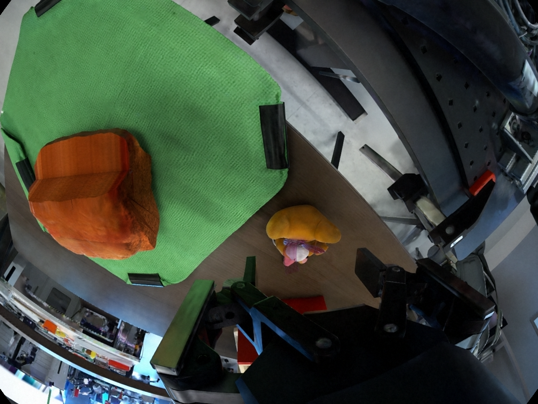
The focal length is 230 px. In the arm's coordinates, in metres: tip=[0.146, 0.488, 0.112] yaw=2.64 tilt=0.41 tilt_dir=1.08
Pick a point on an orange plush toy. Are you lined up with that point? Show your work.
Orange plush toy: at (302, 235)
Spot straight below the gripper: (301, 242)
Offset right in the image ~ 0.001 m
Offset up in the image ~ 0.007 m
Image right, in the arm's axes = (cos(yaw), sin(yaw)) = (cos(2.64), sin(2.64)) = (-0.877, 0.481)
Image up, in the arm's axes = (-sin(yaw), cos(yaw)) = (-0.481, -0.877)
Move = offset right * image right + offset up * image up = 0.001 * (-0.877, 0.481) + 0.007 * (-0.481, -0.877) = (-0.004, -0.006) m
New position = tip + move = (0.146, 0.488) + (-0.004, -0.006) = (0.142, 0.482) m
Distance to move = sqrt((-0.004)**2 + (-0.006)**2) = 0.007 m
Lined up (within 0.02 m)? 0.007 < 0.02, so yes
